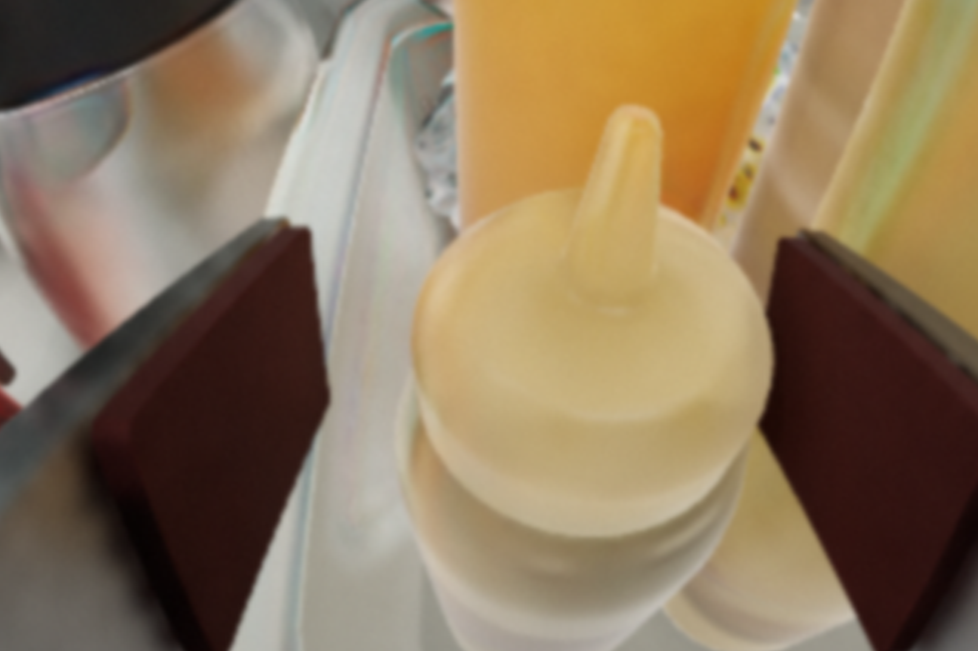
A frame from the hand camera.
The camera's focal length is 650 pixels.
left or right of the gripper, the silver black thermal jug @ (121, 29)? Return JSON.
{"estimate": "left"}
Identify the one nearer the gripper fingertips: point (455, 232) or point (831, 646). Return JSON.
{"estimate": "point (831, 646)"}
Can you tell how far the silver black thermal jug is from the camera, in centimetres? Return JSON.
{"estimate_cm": 11.7}
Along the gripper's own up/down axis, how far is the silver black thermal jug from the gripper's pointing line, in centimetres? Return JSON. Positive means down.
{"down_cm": -4.4}
